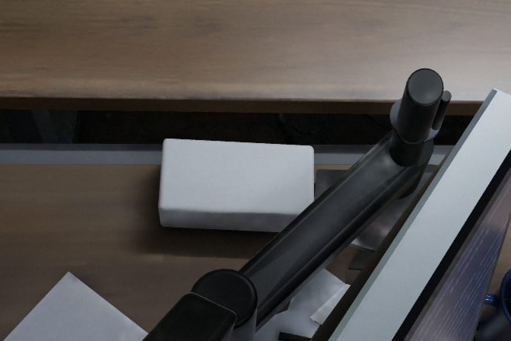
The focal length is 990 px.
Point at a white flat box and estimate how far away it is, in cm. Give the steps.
Location: (217, 200)
Edge pixels: (159, 182), (313, 190)
Apparent size = sqrt((313 - 159)^2 + (190 - 182)^2) = 154 px
True size: about 14.2 cm
Distance = focal length * true size / apparent size = 990 * 14.2 / 154 = 91.3 cm
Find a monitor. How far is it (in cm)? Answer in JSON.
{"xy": [410, 279], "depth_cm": 40.3}
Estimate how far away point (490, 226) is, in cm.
46.1
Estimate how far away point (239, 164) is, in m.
0.92
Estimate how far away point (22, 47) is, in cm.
95.1
